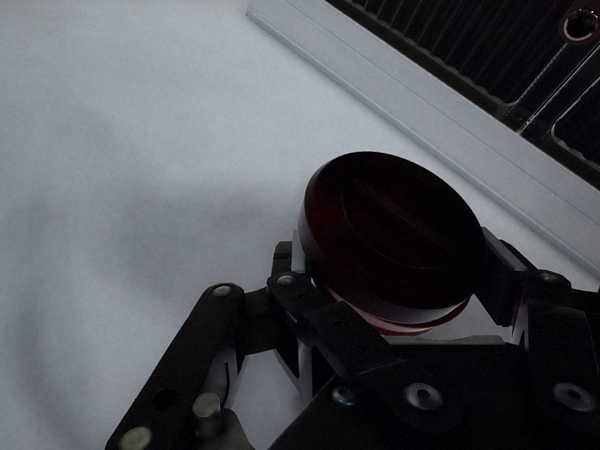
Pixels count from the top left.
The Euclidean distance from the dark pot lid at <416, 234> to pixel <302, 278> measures 1.7 inches.
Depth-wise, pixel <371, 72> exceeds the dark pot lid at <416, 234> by 6.2 inches.
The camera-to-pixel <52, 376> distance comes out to 5.4 inches.
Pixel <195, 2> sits 12.9 inches from the camera.
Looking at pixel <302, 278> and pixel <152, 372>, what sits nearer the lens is pixel <152, 372>.
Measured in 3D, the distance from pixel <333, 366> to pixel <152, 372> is 1.5 inches.
